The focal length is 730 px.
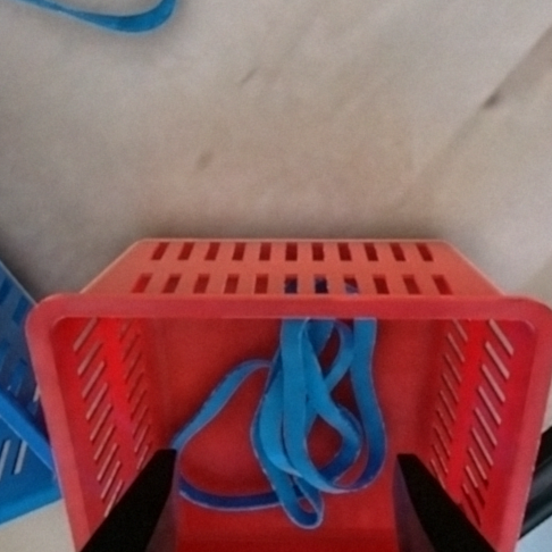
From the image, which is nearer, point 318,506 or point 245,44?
point 245,44

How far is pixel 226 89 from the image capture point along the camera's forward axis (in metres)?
0.185

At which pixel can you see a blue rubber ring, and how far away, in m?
(291, 396), 0.206 m

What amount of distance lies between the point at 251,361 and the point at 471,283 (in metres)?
0.077

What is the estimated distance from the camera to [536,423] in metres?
0.164

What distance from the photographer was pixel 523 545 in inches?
57.49

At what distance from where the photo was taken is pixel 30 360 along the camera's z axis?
0.631 feet

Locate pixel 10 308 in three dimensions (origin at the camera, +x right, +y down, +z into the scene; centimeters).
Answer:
(-7.2, 0.9, 19.8)

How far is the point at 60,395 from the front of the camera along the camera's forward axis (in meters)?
0.163

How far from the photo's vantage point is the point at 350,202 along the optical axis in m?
0.200

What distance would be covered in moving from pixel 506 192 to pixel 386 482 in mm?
110

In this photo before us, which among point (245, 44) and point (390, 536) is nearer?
point (245, 44)

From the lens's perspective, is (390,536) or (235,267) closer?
(235,267)

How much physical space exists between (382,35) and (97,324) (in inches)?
3.94

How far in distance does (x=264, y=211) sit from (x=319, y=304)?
0.059 m

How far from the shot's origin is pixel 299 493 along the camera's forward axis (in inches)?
9.53

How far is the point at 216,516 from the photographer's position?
0.856ft

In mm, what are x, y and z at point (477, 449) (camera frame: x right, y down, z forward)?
(53, 46, 192)
